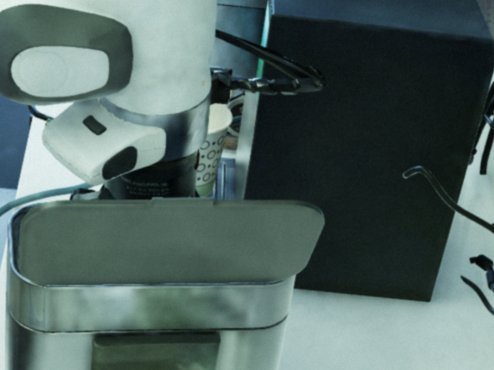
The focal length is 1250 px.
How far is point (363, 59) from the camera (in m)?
1.225
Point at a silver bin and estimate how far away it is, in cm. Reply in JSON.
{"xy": [197, 300], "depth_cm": 103.8}
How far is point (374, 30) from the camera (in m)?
1.206
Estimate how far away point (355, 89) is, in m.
1.244
